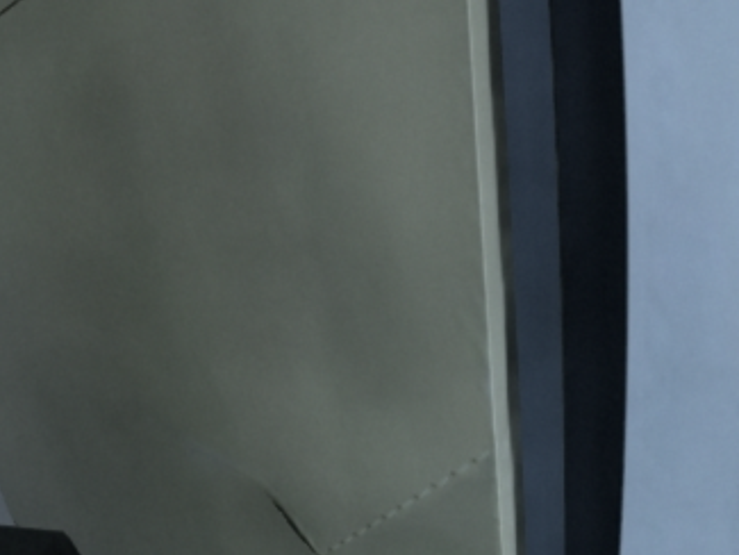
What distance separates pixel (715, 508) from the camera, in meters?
~0.149 m
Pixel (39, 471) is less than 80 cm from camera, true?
yes
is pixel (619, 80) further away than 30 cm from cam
no
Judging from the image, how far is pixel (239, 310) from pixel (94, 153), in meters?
~0.125 m
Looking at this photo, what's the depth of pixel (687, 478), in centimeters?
~15.3 cm
